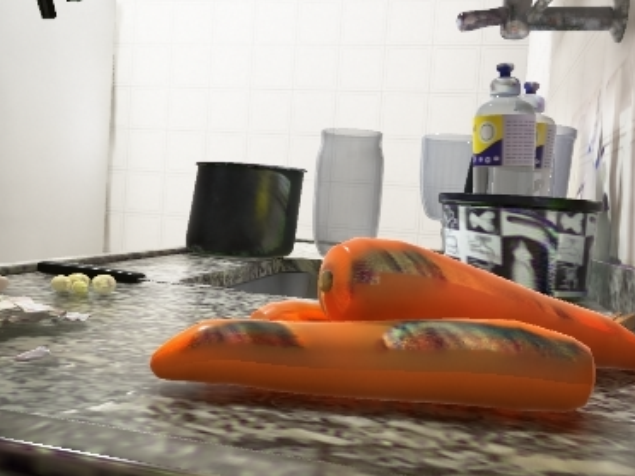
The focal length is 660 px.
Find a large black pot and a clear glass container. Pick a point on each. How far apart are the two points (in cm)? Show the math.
Large black pot: at (231, 197), depth ≈ 86.1 cm
Clear glass container: at (333, 217), depth ≈ 93.9 cm
Difference across the image ≈ 14.1 cm
Depth difference = 93.9 - 86.1 = 7.8 cm
Distance = sqrt(difference across the image^2 + depth difference^2) = sqrt(14.1^2 + 7.8^2) = 16.1 cm
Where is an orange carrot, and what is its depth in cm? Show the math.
Position in the image: (507, 350)
Edge pixels: (169, 340), (595, 371)
Size in the image = sqrt((595 - 169)^2 + (371 - 340)^2) = 427 px
Physical size ≈ 16.4 cm
Distance = focal length * physical size / size in the image = 660 * 16.4 / 427 = 25.3 cm
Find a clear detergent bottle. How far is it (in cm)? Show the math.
Position in the image: (504, 140)
Edge pixels: (473, 129), (535, 129)
Size in the image = 535 - 473 = 62 px
Physical size ≈ 6.0 cm
Distance = focal length * physical size / size in the image = 660 * 6.0 / 62 = 63.9 cm
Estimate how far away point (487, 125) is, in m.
0.654
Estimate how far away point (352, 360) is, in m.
0.252
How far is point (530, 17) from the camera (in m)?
0.655
